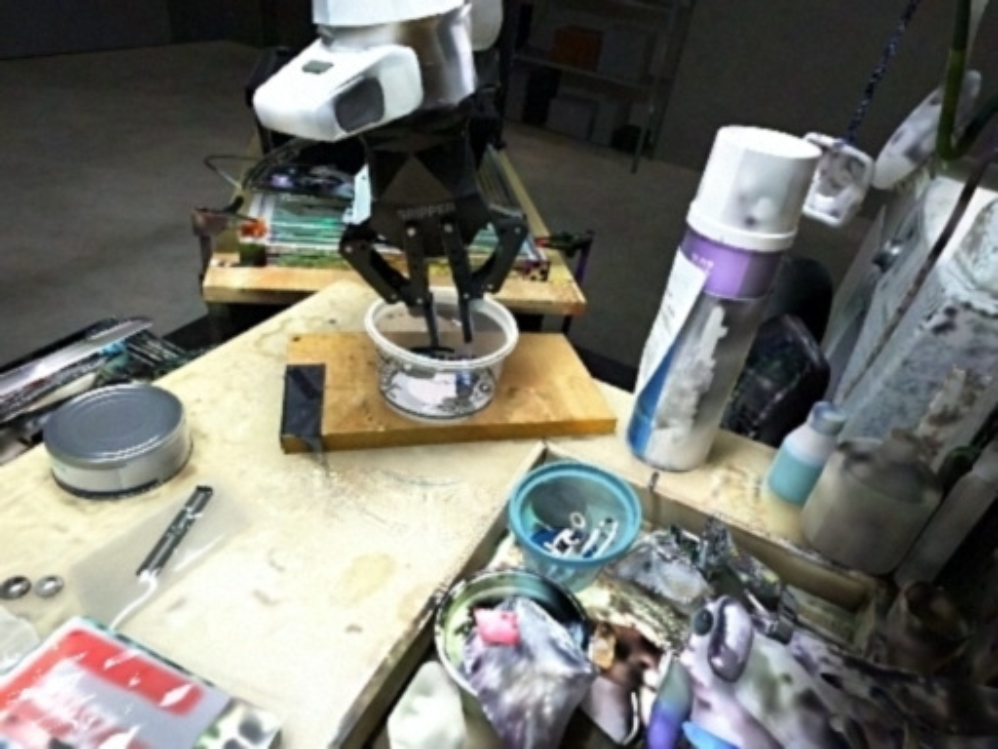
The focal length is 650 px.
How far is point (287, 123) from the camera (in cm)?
34.6
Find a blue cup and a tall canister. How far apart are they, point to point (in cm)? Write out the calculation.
Blue cup: at (570, 549), depth ≈ 40.8 cm
Tall canister: at (687, 373), depth ≈ 47.4 cm
Gap across the image ≈ 14.4 cm
Depth gap = 47.4 - 40.8 = 6.6 cm
Straight-line distance = sqrt(gap across the image^2 + depth gap^2) = sqrt(14.4^2 + 6.6^2) = 15.8 cm
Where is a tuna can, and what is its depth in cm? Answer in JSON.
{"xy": [90, 447], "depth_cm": 41.9}
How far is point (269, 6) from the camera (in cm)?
137.1
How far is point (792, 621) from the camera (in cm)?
34.3
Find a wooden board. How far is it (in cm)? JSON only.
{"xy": [318, 387], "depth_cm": 52.3}
